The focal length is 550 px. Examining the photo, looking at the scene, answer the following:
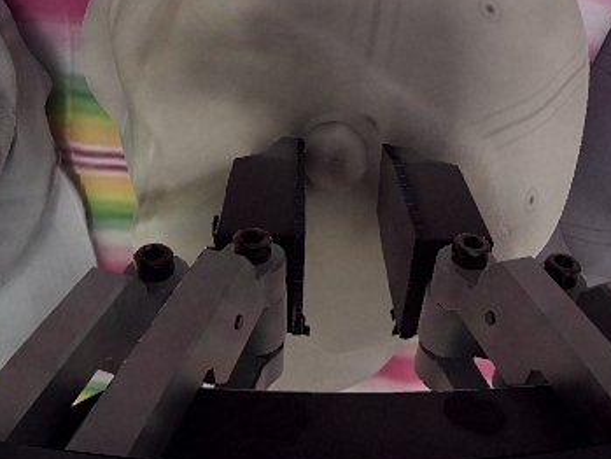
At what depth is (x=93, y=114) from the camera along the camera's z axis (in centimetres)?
22.8

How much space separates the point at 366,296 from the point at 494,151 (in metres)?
0.054

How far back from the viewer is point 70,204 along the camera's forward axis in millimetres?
243

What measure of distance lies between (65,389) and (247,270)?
0.082ft

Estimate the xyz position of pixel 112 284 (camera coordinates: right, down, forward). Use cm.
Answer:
(-2.1, 0.6, 5.7)

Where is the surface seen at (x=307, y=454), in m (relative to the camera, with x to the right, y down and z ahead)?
(0.000, 0.021, 0.047)

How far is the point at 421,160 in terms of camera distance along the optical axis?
0.345 feet

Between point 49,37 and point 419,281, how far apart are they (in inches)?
7.68

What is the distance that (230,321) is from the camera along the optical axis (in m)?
0.060

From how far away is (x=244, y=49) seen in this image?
0.373ft

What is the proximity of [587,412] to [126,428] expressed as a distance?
0.140 feet

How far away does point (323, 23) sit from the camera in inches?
4.39

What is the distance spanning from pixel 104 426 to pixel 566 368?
0.144 feet

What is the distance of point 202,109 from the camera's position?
0.408ft

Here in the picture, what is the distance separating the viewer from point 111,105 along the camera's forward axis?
0.175 m

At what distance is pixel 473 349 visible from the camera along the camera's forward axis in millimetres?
79

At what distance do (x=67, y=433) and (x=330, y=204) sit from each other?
8.7 centimetres

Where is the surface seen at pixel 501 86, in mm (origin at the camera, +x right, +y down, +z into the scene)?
(46, -33, 120)
